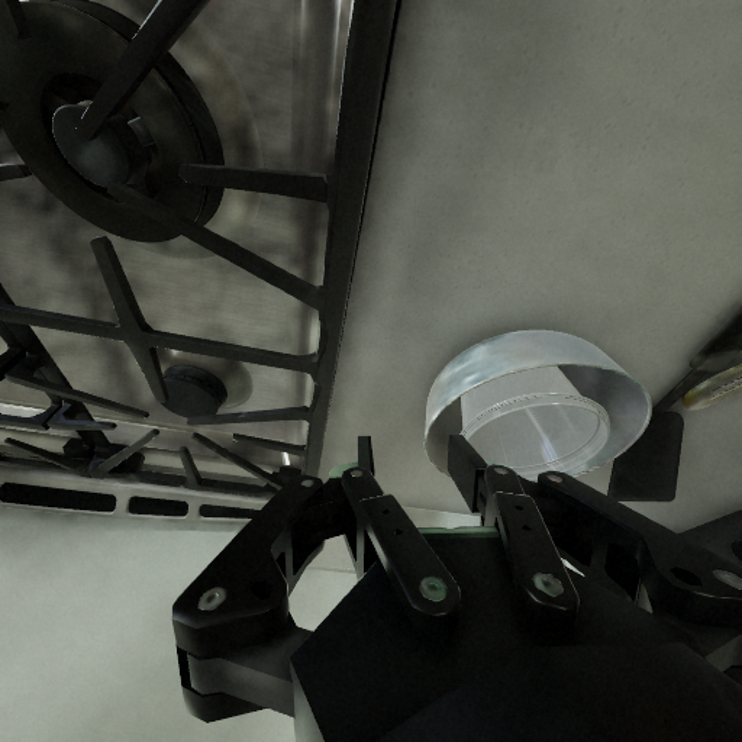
Determine if the end effector, advanced 19 cm along its pointing direction, would still be short of point (564, 315). Write 1 for yes and 0 for no.
0

In the gripper's camera frame: up or down to point at point (452, 47)?
Up.

Relative move from jaws to point (278, 241)?
9.0 cm left; 13.1 cm up; 11.5 cm forward.

lateral offset of point (564, 315) from the gripper fingers?
14.7 cm right.

Measure the sideways offset of point (452, 47) from the jaws.
2.2 cm right.

How far ahead of the fingertips, in the direction they point, is point (452, 47)?
2.5 cm.

